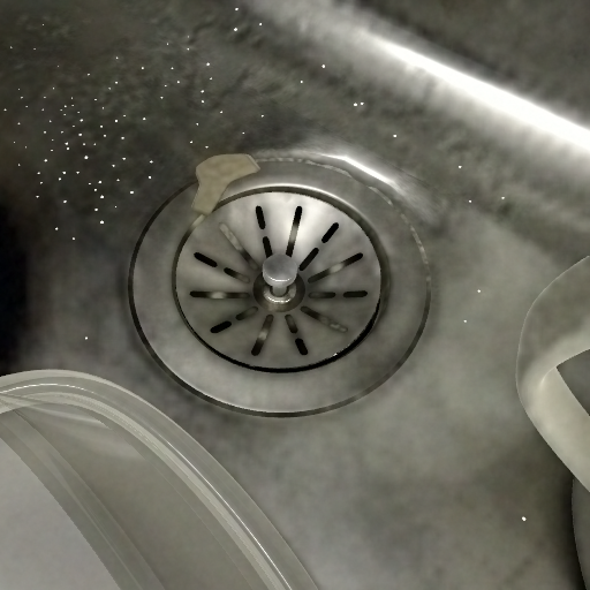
The sink drain strainer @ (272, 308) to pixel (198, 203), how far? Use centimetres. -> 5.4 centimeters.
If I'm looking through this camera, how far away is the sink drain strainer @ (272, 308)? Use centimetres. -> 18.0 centimeters.
Is the separation between pixel (74, 326) and the camera under 9.4 centimeters? Answer yes or no. -> No.
